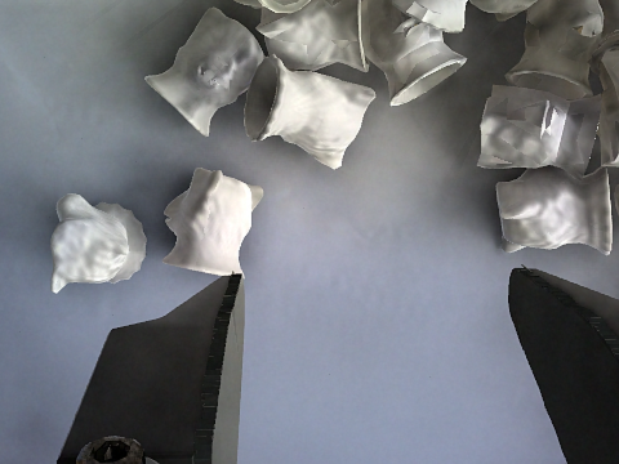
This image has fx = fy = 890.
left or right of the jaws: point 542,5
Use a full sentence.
To grasp point 542,5, the jaws have to slide right.
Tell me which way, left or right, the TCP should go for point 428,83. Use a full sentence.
Aligning the TCP with point 428,83 requires a shift to the right.
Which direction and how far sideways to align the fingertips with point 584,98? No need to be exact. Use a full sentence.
For the fingers to line up with point 584,98, the hand should shift 7 centimetres right.
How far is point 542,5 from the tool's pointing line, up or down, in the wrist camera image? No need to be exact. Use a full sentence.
According to the wrist camera, point 542,5 sits relative to the claw's center line at 3 centimetres up.
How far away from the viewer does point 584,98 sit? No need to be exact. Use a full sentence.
Point 584,98 appears at a camera distance of 25 centimetres.
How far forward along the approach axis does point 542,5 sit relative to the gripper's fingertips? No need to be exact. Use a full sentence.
Along where the gripper points, the separation between its tips and point 542,5 is 13 centimetres.
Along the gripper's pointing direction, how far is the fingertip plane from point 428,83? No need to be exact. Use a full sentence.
The fingertips would draw level with point 428,83 after a forward move of 14 centimetres.
